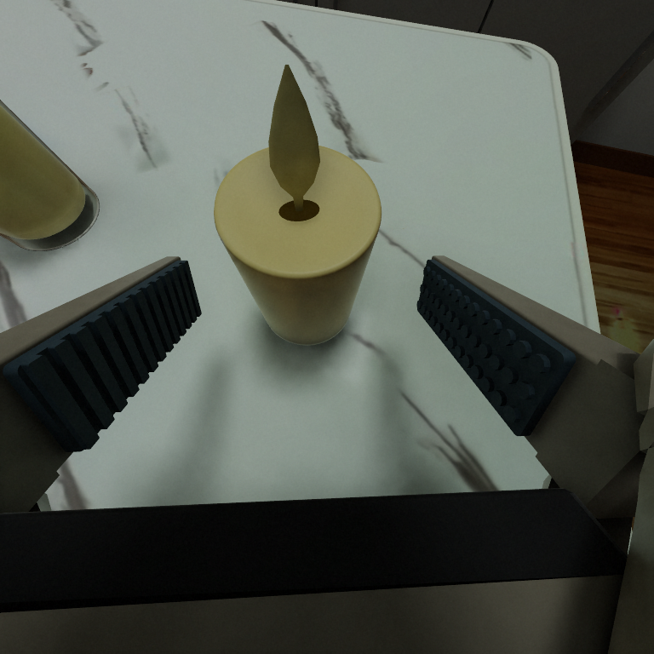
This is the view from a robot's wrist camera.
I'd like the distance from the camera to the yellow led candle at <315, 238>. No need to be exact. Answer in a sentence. Its depth is about 7 cm.
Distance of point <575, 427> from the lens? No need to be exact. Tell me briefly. 4 cm or so.
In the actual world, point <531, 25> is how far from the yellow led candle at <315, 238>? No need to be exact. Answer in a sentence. My estimate is 96 cm.
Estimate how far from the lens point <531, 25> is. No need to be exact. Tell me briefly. 58 cm or so.
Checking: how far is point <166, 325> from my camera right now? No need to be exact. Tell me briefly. 7 cm, roughly.
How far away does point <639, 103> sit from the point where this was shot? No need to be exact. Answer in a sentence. It's 99 cm away.
